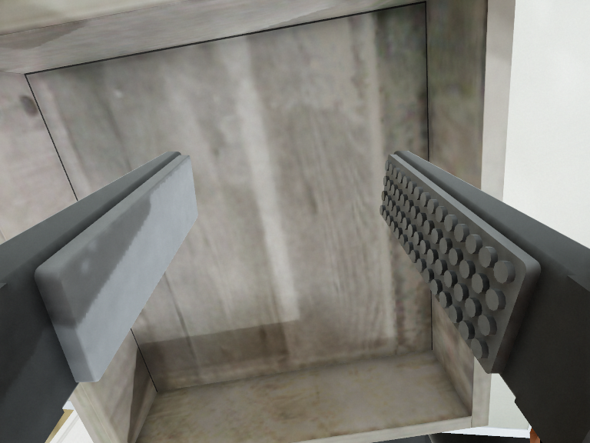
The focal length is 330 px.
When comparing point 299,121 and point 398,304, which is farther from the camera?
point 398,304

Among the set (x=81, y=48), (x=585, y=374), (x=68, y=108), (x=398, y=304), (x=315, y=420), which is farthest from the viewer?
(x=398, y=304)

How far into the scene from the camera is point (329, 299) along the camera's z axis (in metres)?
0.28

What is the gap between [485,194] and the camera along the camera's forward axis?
6.4 centimetres

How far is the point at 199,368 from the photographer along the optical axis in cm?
29.6

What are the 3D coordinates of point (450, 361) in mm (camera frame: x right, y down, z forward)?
(123, 110, 257)

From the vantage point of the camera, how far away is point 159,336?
0.28m

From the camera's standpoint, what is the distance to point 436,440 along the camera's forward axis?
1.743ft

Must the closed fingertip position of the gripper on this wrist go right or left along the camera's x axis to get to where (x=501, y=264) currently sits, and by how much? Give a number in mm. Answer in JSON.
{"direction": "right", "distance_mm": 31}

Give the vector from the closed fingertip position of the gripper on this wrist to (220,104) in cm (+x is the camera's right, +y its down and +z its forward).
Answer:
(-4.8, -6.5, 11.1)

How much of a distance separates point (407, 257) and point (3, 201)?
267mm

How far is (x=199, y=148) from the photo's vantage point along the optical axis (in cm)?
22.8

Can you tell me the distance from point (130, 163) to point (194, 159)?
1.79 inches

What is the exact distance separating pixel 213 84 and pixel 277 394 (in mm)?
250

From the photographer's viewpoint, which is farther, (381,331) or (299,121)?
(381,331)

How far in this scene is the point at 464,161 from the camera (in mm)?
187

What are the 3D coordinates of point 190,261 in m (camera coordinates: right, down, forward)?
(-0.082, 0.032, 0.258)

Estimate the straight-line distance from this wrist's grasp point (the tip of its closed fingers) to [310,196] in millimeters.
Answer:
136

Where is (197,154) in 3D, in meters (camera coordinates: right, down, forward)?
(-0.069, -0.047, 0.229)

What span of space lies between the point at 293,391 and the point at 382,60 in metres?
0.27

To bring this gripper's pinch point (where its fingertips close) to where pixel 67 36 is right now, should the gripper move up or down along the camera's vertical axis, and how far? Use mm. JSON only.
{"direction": "up", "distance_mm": 70}

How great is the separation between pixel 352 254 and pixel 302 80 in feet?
0.44

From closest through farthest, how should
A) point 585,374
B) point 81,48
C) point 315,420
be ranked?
point 585,374 → point 81,48 → point 315,420

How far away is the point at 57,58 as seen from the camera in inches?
7.27

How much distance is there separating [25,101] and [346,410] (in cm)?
31.0

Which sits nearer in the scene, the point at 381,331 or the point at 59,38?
the point at 59,38

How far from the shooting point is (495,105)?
0.526 ft
